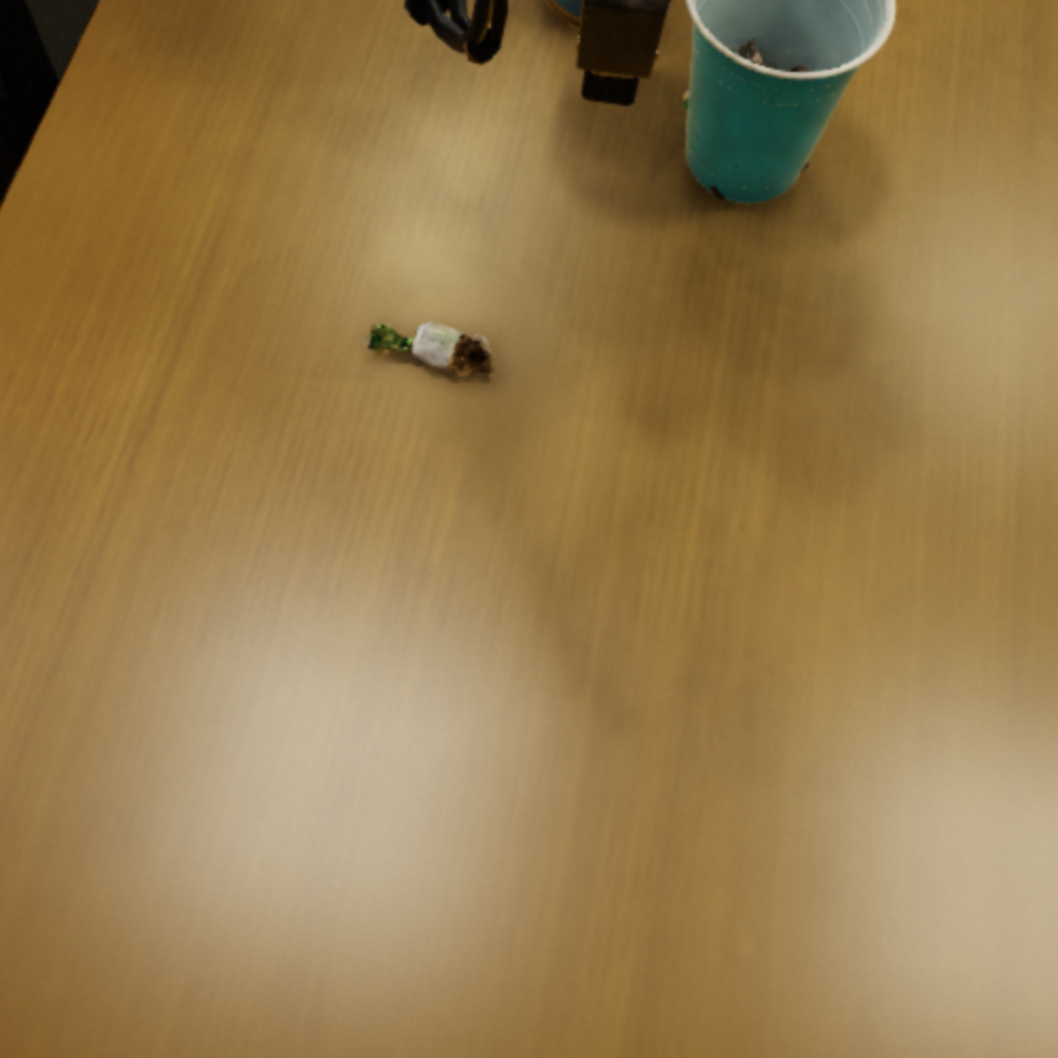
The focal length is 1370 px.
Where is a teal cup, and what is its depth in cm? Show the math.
Location: (800, 7)
Opposite edges: (692, 60), (869, 57)
Size in the image = √((869 - 692)² + (60 - 57)²) = 177 px
True size ≈ 8.3 cm
Depth = focal length · true size / size in the image = 1370 · 8.3 / 177 = 64.2 cm
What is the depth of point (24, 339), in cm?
63.6
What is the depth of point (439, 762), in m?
0.557
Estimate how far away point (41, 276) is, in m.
0.652
